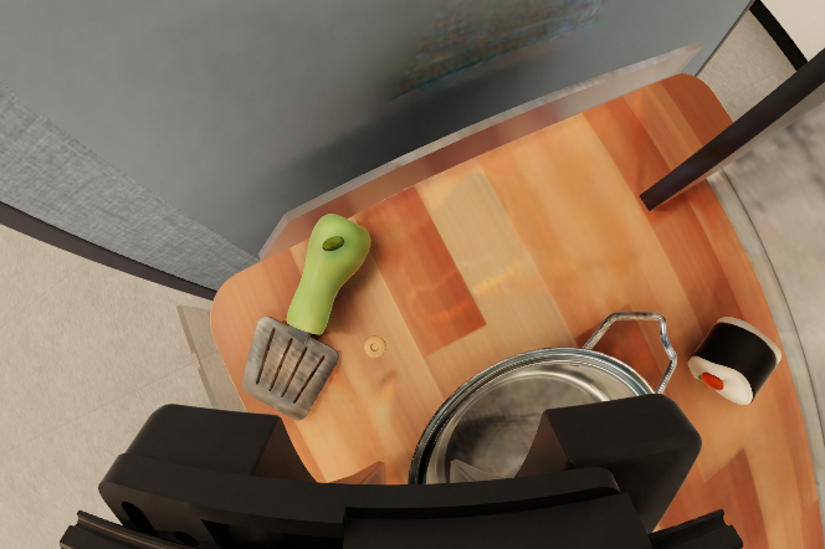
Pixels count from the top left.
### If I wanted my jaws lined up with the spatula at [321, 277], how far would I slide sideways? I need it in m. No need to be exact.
My estimate is 0.03 m to the left.

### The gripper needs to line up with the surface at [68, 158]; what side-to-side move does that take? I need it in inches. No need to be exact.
7 in to the left, approximately.

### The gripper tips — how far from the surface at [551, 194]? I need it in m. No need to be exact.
roughly 0.13 m

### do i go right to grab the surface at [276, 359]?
No

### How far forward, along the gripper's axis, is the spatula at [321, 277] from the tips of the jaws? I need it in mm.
27 mm or so.

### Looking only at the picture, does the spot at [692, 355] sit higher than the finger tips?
Yes.

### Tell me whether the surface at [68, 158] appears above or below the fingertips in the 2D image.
The surface at [68, 158] appears above the fingertips in the 2D image.

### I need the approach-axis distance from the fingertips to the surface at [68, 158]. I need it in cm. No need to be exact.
6 cm in the pointing direction.

